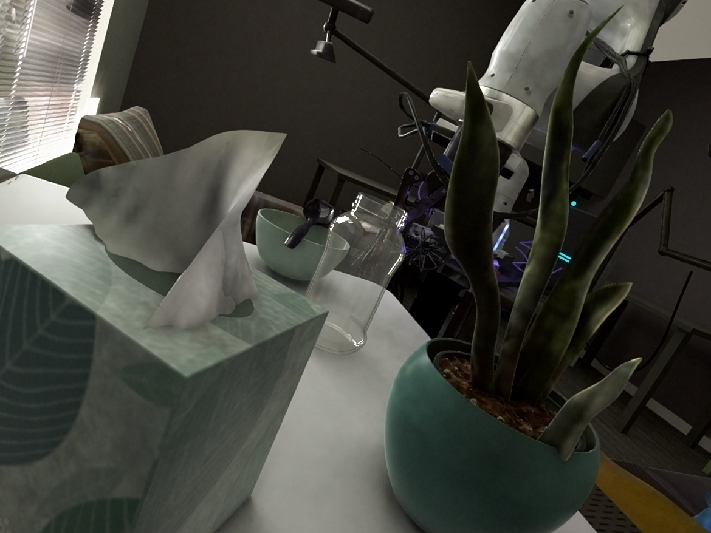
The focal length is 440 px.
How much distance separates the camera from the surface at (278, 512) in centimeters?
About 26.4 cm.
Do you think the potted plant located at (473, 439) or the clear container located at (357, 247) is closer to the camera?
Looks like the potted plant.
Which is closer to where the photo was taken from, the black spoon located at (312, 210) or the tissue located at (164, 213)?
I'd say the tissue.
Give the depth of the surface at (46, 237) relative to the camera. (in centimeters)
18.1 cm, roughly.
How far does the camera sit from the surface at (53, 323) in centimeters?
It's about 15.2 cm away.
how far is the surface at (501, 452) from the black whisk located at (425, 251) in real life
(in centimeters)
Somewhere around 43.3 cm.
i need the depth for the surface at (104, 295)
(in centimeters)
Looks like 15.7 cm.
